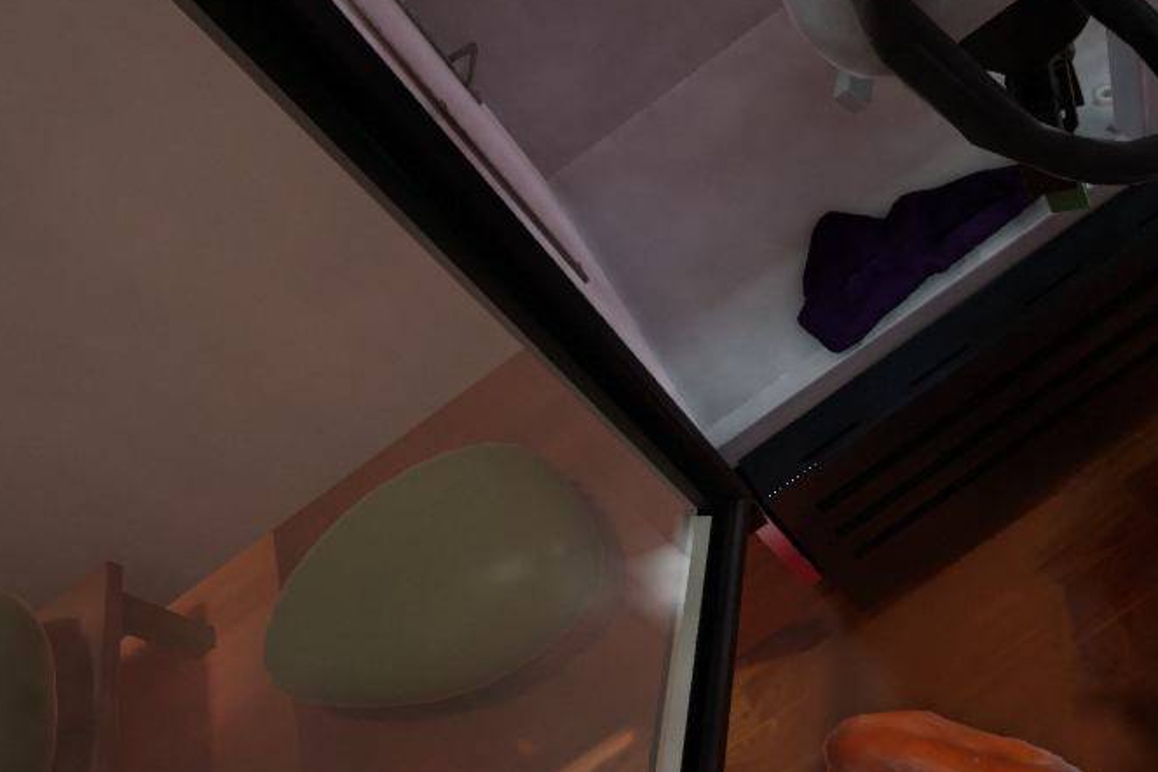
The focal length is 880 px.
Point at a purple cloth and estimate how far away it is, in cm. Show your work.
Pixel: (867, 264)
Opposite edges: (798, 312), (974, 172)
Size in pixels = √((974 − 798)² + (312 − 172)²) = 225 px
True size ≈ 19.4 cm
Depth = focal length × true size ÷ size in pixels = 880 × 19.4 ÷ 225 = 75.9 cm
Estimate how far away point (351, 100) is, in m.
0.385
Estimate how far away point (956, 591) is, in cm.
93.2
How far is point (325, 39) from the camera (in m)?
0.365
